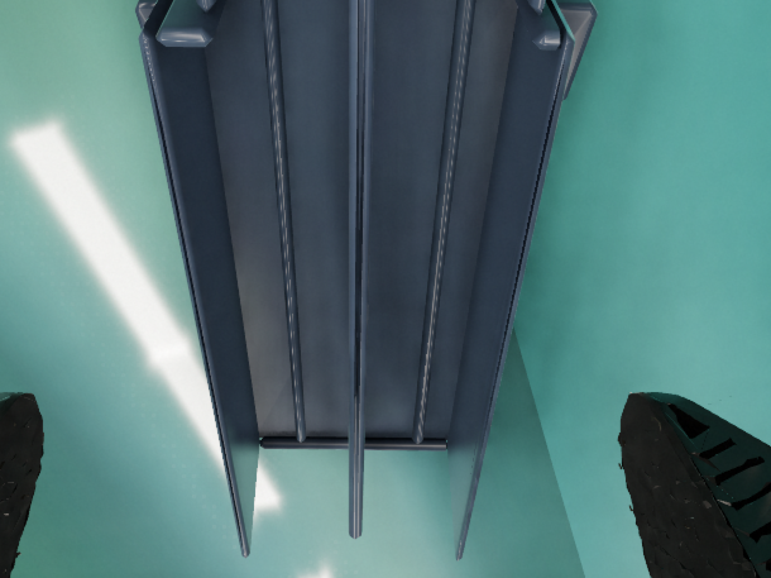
If the hand keeps moving straight where it points, how far until the fingertips are level with the dark plastic housing at (340, 247)? 34 mm
Sideways distance, fingertips to the surface at (192, 416)? left by 29 mm
Need depth of the surface at (192, 416) from the camera. 169 mm
